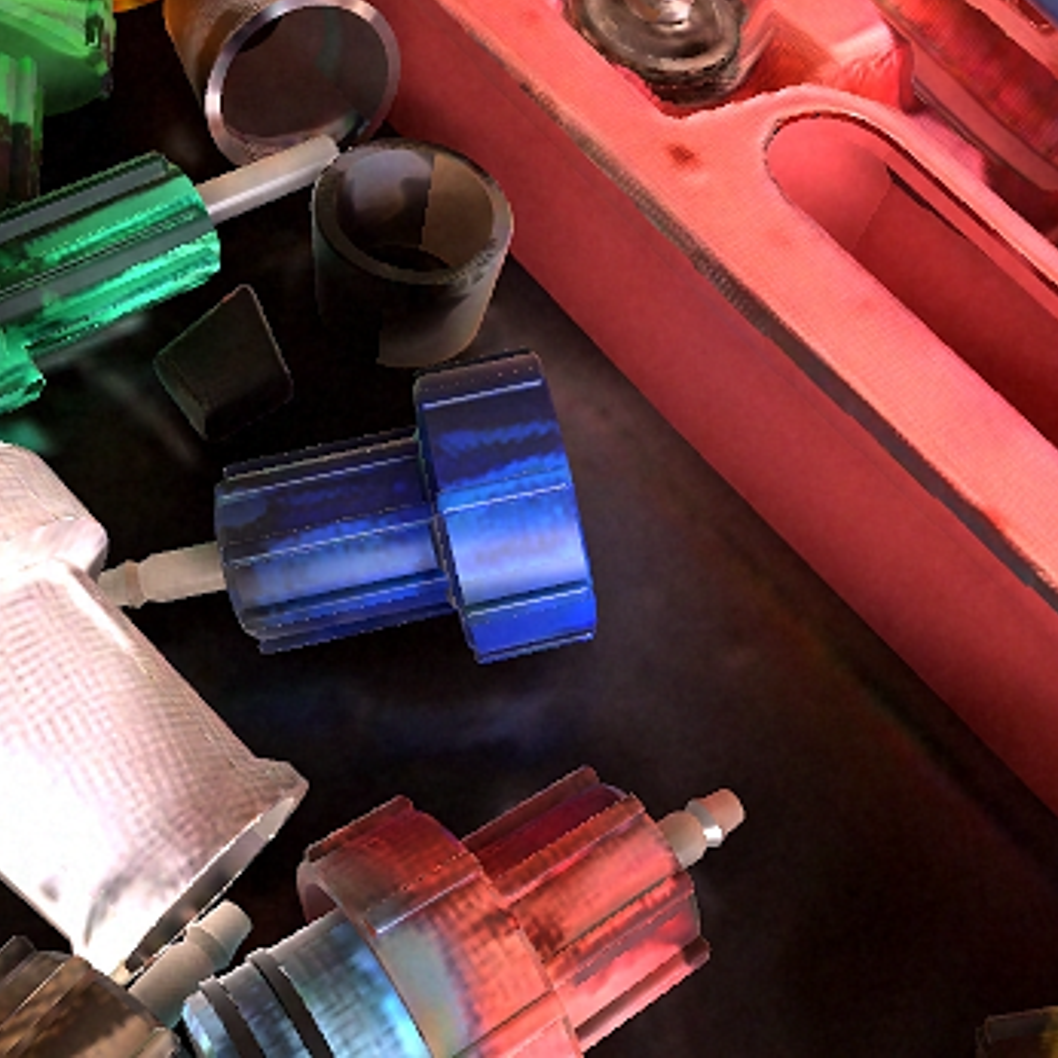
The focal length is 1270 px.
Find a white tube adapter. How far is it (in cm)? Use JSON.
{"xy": [1, 576], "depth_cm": 18.1}
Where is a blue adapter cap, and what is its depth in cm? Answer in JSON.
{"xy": [493, 487], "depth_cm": 20.1}
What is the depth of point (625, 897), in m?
0.182
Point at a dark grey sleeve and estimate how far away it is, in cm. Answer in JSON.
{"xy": [221, 4], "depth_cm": 26.2}
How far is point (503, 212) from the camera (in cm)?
26.0
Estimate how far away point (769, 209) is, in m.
0.246
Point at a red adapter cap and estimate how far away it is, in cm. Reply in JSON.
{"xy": [542, 918], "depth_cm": 17.7}
